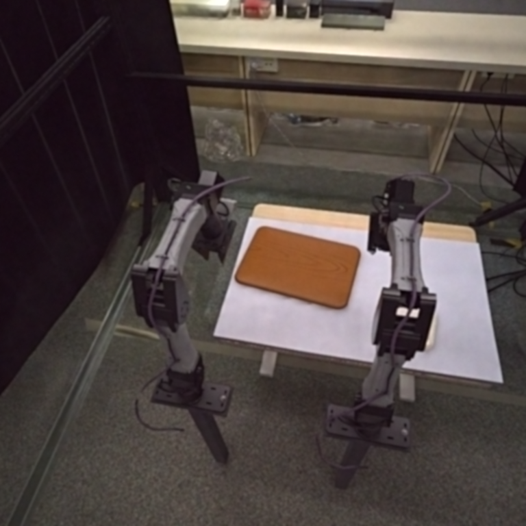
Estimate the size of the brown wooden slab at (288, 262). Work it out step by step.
True span ≈ 37.3 cm
Edge pixels: (246, 251), (354, 280)
Apparent span = √((354 - 246)² + (280 - 251)²) = 112 px
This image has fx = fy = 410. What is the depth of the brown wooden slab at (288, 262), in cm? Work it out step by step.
Distance = focal length · true span / apparent span = 410 · 37.3 / 112 = 136.5 cm
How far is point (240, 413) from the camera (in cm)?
173.3
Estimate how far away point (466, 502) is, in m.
1.493
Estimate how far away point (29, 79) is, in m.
1.508
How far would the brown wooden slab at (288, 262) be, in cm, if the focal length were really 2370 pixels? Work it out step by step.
Distance = focal length · true span / apparent span = 2370 · 37.3 / 112 = 789.3 cm
